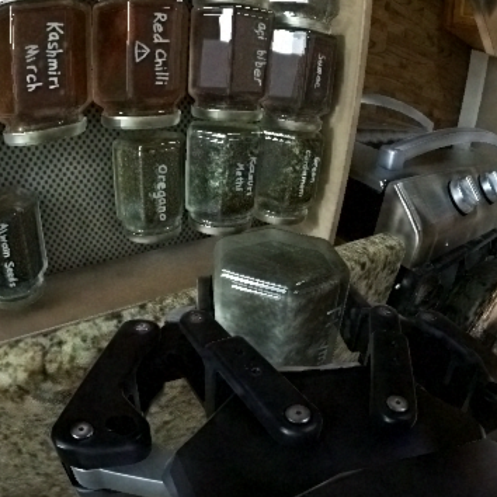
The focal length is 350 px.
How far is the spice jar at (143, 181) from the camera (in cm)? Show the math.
Real span ~ 6.0 cm
Opposite edges: (113, 181), (185, 181)
Span in pixels = 185 - 113 = 72 px
Depth = focal length * real span / span in pixels = 350 * 6.0 / 72 = 29.2 cm
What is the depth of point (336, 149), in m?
0.338
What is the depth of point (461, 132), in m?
0.436
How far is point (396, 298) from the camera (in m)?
0.386
